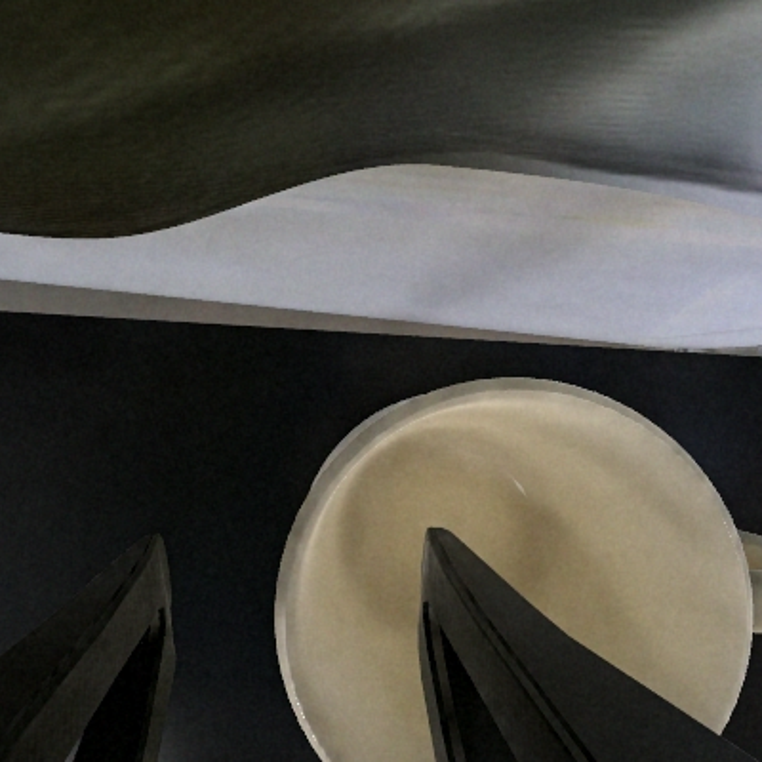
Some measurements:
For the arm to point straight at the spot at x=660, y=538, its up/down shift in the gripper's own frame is 0.5 inches down.
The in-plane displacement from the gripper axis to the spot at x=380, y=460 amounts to 1.0 inches to the right and 0.7 inches down.
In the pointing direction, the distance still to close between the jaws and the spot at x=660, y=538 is 0.6 inches.
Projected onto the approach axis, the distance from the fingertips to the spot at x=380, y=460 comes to 2.2 inches.
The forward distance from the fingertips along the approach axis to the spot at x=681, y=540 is 0.4 inches.
